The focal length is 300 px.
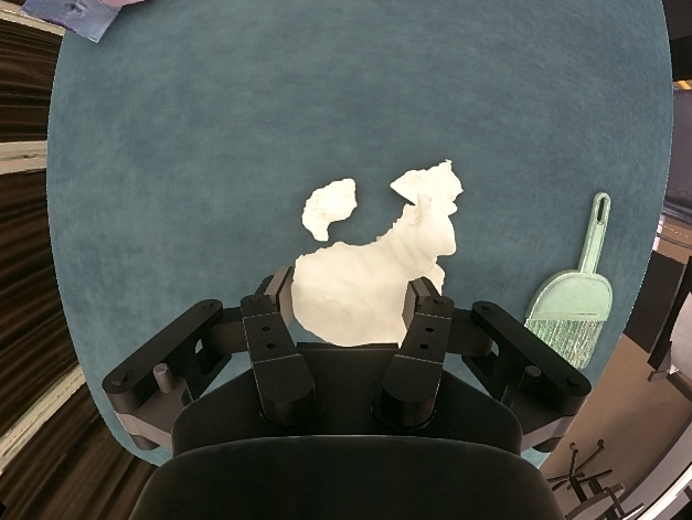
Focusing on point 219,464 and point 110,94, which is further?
point 110,94

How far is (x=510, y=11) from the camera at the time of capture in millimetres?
167

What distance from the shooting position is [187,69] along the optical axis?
190mm

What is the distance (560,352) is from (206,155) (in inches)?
15.13

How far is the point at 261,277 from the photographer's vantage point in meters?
0.243

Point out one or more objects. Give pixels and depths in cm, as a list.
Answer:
- paper scrap [362,279]: 12.8 cm
- broom [576,303]: 23.7 cm

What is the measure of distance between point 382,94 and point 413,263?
0.142 m

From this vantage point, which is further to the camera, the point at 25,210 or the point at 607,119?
the point at 25,210

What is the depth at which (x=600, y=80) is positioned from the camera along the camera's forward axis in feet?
0.582

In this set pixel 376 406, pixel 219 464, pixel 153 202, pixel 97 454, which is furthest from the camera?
pixel 97 454

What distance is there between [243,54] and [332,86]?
7.7 centimetres

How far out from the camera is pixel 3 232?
0.874 ft

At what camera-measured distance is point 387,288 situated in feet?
0.439

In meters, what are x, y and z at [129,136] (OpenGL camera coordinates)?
(-0.191, 0.110, -0.206)

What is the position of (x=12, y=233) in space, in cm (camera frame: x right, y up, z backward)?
(-56.3, 4.5, -28.8)

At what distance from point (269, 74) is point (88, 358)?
1.317 feet

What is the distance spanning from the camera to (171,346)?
3.16 inches

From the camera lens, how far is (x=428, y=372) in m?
0.063
